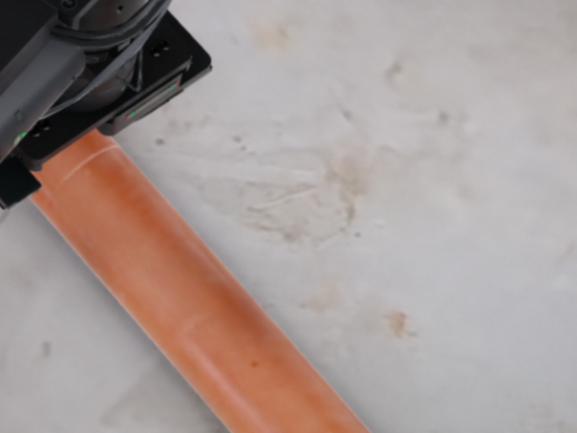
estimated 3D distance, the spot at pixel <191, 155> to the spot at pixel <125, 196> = 9 centimeters
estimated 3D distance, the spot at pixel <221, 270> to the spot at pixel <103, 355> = 9 centimeters
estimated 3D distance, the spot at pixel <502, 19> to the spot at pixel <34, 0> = 43 centimeters
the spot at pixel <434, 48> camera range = 101 centimeters
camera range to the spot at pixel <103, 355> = 90 centimeters
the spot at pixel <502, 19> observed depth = 102 centimeters
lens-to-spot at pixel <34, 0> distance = 66 centimeters
